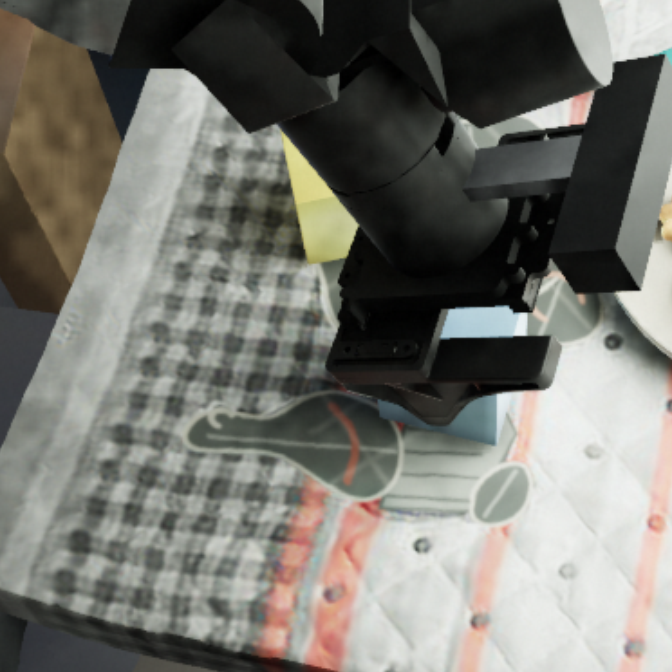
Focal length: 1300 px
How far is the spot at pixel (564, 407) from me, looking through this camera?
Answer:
0.653 m, roughly.
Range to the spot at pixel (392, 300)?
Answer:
0.537 m or so.
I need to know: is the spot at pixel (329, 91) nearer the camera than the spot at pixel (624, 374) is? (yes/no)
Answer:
Yes
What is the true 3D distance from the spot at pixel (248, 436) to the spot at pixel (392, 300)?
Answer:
The distance is about 0.159 m.
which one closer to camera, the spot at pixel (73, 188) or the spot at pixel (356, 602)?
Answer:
the spot at pixel (356, 602)
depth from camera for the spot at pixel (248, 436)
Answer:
The spot at pixel (248, 436) sits about 0.665 m away.
